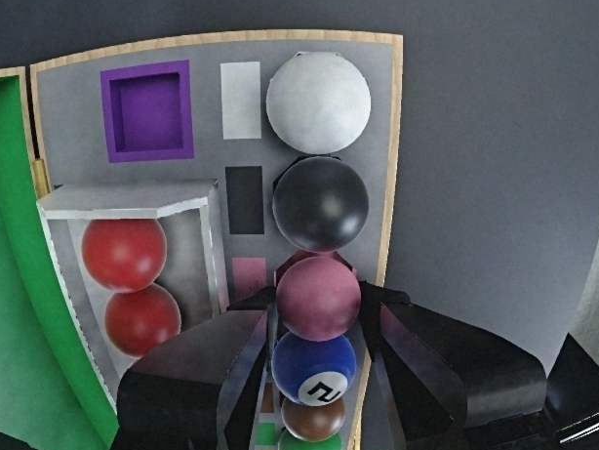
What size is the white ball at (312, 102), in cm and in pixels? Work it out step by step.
True size ~ 2.8 cm
Opposite edges: (266, 102), (370, 102)
Size in the image = 370 - 266 = 104 px
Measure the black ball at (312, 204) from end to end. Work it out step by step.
True size ~ 2.8 cm
Opposite edges: (273, 204), (369, 204)
Size in the image = 369 - 273 = 96 px
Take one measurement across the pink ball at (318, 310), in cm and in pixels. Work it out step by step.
True size ~ 2.9 cm
Opposite edges: (318, 256), (318, 341)
Size in the image = 341 - 256 = 85 px
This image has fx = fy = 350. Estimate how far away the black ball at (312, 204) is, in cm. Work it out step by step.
Depth = focal length * true size / size in the image = 350 * 2.8 / 96 = 10.2 cm
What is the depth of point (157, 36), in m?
0.127
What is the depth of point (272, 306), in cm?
10.6
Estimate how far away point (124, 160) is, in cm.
11.0
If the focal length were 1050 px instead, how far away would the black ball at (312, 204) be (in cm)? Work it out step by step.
Depth = focal length * true size / size in the image = 1050 * 2.8 / 96 = 30.6 cm
